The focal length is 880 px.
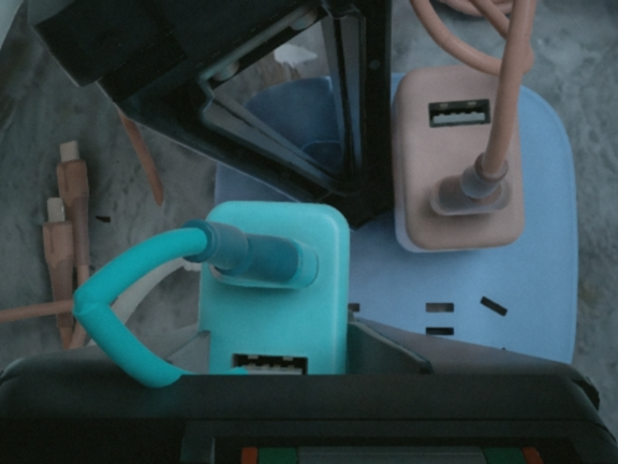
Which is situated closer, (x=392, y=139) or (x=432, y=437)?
(x=432, y=437)

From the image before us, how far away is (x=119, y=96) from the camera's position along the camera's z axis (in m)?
0.18

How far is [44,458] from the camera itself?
0.09 metres

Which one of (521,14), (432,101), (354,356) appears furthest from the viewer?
(432,101)

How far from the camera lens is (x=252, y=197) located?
0.24 meters

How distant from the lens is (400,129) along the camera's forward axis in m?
0.19

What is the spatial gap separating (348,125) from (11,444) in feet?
0.48

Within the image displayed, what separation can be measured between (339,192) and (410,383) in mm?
124

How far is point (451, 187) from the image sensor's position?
17.3cm

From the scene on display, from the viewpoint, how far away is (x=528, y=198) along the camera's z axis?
9.35 inches

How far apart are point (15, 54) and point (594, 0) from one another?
180 millimetres

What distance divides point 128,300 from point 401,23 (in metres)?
0.12

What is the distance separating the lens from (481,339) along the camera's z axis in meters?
0.24

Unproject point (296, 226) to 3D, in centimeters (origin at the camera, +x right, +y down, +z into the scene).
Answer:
(-0.2, -0.1, 15.1)

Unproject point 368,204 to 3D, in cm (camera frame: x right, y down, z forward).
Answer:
(1.5, -0.7, 22.9)

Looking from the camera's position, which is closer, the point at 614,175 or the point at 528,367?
the point at 528,367

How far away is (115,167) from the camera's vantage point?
273 millimetres
